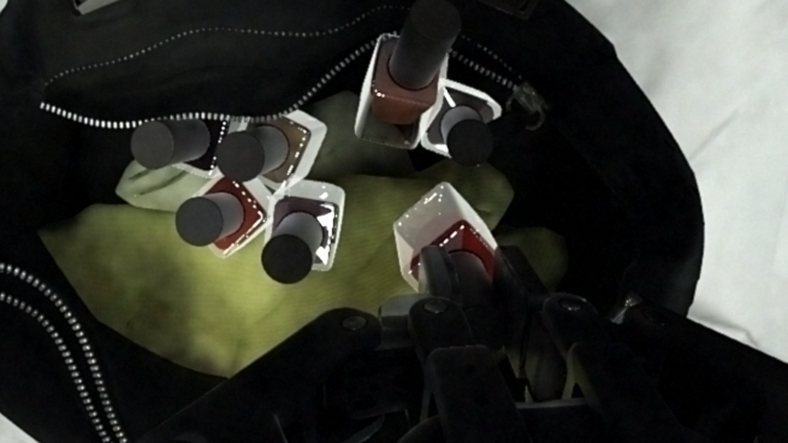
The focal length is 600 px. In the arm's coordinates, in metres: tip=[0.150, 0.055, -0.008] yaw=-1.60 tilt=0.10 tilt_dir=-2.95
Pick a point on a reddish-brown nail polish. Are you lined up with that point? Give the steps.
Reddish-brown nail polish: at (391, 106)
Going straight down, the gripper lands at: (463, 266)
Error right in the picture ≈ -0.018 m
Error up in the picture ≈ 0.033 m
Picture right, in the arm's axes = (cos(yaw), sin(yaw)) = (cos(-1.60), sin(-1.60)) = (-0.029, -1.000)
Picture up, in the arm's axes = (-sin(yaw), cos(yaw)) = (1.000, -0.029)
Move = error right × picture right + error up × picture up = -0.018 × (-0.029, -1.000) + 0.033 × (1.000, -0.029) = (0.034, 0.017) m
New position = tip + move = (0.150, 0.055) + (0.034, 0.017) = (0.184, 0.072) m
Length of the move = √(0.034² + 0.017²) = 0.038 m
Lined up (within 0.02 m)? 0.038 ≥ 0.02, so no
